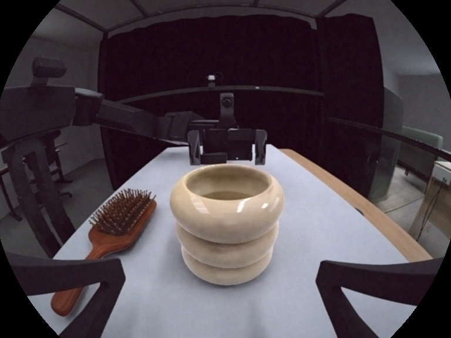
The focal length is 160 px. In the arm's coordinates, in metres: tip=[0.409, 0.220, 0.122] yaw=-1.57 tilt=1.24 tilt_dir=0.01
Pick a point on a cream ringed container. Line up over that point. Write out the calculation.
Cream ringed container: at (238, 229)
Going straight down, the gripper lands at: (224, 326)
Gap right in the image: about 0.011 m
Gap up in the image: about 0.040 m
Image right, in the arm's axes = (cos(yaw), sin(yaw)) = (cos(-1.57), sin(-1.57)) = (0.001, -1.000)
Image up, in the arm's axes = (-sin(yaw), cos(yaw)) = (1.000, 0.001)
Move = gap right * image right + gap up * image up = 0.011 * (0.001, -1.000) + 0.040 * (1.000, 0.001) = (0.040, -0.011) m
Target = tip + move = (0.409, 0.220) + (0.040, -0.011) = (0.449, 0.209) m
Length of the move = sqrt(0.040^2 + (-0.011)^2) = 0.041 m
Lined up before the move (within 0.02 m)? 0.041 >= 0.02, so no
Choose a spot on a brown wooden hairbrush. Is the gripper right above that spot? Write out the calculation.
Brown wooden hairbrush: at (117, 223)
Going straight down, the gripper lands at: (224, 326)
Gap right in the image: about -0.148 m
Gap up in the image: about 0.105 m
Image right, in the arm's axes = (cos(yaw), sin(yaw)) = (cos(-1.57), sin(-1.57)) = (0.001, -1.000)
Image up, in the arm's axes = (-sin(yaw), cos(yaw)) = (1.000, 0.001)
Move = gap right * image right + gap up * image up = -0.148 * (0.001, -1.000) + 0.105 * (1.000, 0.001) = (0.105, 0.148) m
Target = tip + move = (0.409, 0.220) + (0.105, 0.148) = (0.514, 0.368) m
Length of the move = sqrt(0.105^2 + 0.148^2) = 0.181 m
Lined up (within 0.02 m)? 0.181 >= 0.02, so no
